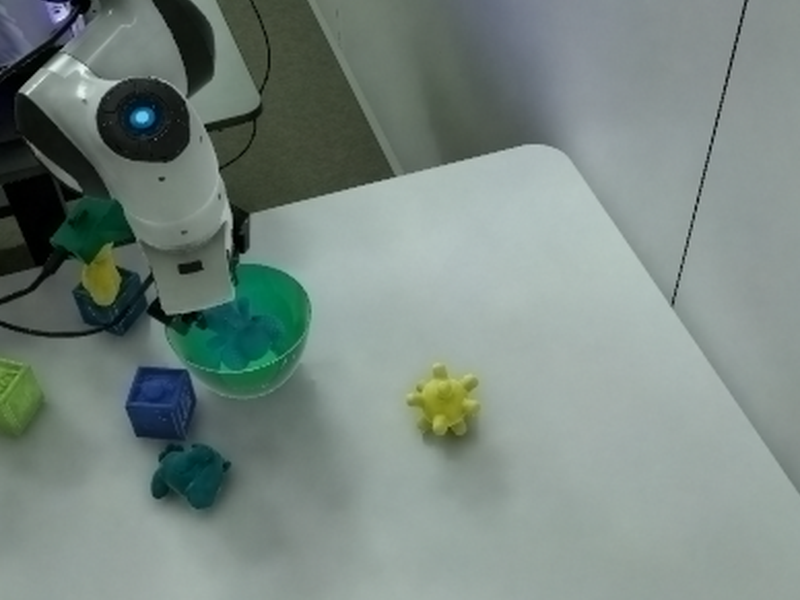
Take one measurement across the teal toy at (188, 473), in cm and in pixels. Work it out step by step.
Actual size ≈ 6.4 cm
Endpoints: (158, 465), (222, 482)
Apparent size = √((222 − 158)² + (482 − 465)²) = 66 px
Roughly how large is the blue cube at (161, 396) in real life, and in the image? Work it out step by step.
Actual size ≈ 7.4 cm
Endpoints: (158, 438), (164, 367)
Apparent size = √((164 − 158)² + (438 − 367)²) = 71 px
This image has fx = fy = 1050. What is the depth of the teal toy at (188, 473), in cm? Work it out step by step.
Distance from the camera = focal length × actual size ÷ apparent size = 1050 × 6.4 ÷ 66 = 101.8 cm
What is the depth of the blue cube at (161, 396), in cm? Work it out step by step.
Distance from the camera = focal length × actual size ÷ apparent size = 1050 × 7.4 ÷ 71 = 109.4 cm
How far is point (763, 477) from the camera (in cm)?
101.4
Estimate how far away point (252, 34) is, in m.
2.672
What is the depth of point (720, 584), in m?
0.945
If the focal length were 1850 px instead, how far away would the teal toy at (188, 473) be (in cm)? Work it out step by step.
Distance from the camera = focal length × actual size ÷ apparent size = 1850 × 6.4 ÷ 66 = 179.4 cm
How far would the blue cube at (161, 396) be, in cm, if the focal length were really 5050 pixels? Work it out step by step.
Distance from the camera = focal length × actual size ÷ apparent size = 5050 × 7.4 ÷ 71 = 526.3 cm
